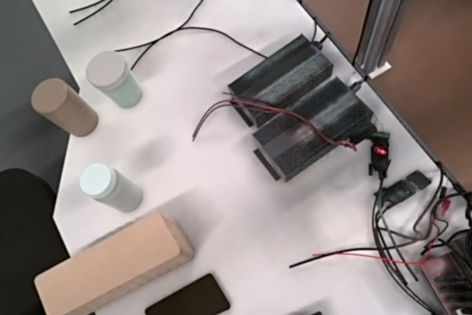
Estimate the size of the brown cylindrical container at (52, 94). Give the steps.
True size ≈ 14.1 cm
Edges: (36, 87), (96, 127)
Size in the image = √((96 − 36)² + (127 − 87)²) = 72 px
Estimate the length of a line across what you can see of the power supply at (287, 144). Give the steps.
True size ≈ 11.7 cm
Edges: (261, 163), (312, 127)
Size in the image = √((312 − 261)² + (163 − 127)²) = 62 px
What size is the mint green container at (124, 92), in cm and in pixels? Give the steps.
True size ≈ 13.0 cm
Edges: (93, 56), (138, 102)
Size in the image = √((138 − 93)² + (102 − 56)²) = 64 px
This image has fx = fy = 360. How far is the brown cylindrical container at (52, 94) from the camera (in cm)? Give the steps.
Depth = focal length × true size ÷ size in the image = 360 × 14.1 ÷ 72 = 70.5 cm
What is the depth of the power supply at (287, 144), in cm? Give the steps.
Depth = focal length × true size ÷ size in the image = 360 × 11.7 ÷ 62 = 67.9 cm
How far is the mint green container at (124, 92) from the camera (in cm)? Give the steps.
Depth = focal length × true size ÷ size in the image = 360 × 13.0 ÷ 64 = 73.1 cm
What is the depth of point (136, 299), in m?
0.640
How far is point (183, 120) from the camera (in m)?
0.763
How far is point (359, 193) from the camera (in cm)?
64.2
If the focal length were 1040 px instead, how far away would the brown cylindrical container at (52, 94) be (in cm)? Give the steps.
Depth = focal length × true size ÷ size in the image = 1040 × 14.1 ÷ 72 = 203.7 cm
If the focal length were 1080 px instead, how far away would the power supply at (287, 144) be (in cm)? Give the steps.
Depth = focal length × true size ÷ size in the image = 1080 × 11.7 ÷ 62 = 203.8 cm
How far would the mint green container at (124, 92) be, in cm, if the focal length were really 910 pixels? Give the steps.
Depth = focal length × true size ÷ size in the image = 910 × 13.0 ÷ 64 = 184.8 cm
